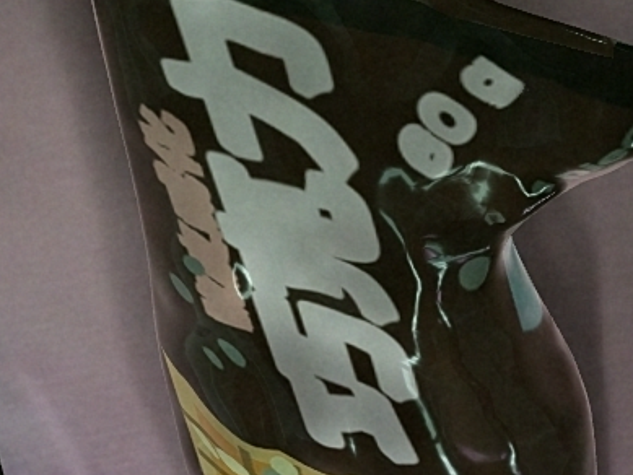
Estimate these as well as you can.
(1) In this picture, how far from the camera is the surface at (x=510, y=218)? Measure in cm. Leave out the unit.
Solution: 11.6
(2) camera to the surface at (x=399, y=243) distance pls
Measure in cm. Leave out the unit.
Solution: 11.9
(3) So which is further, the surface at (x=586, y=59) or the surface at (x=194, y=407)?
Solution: surface at (x=194, y=407)
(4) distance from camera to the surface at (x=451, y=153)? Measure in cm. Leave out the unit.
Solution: 11.2
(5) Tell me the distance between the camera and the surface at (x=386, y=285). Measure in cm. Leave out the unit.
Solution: 12.3
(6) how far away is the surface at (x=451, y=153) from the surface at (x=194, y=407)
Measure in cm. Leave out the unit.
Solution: 7.3
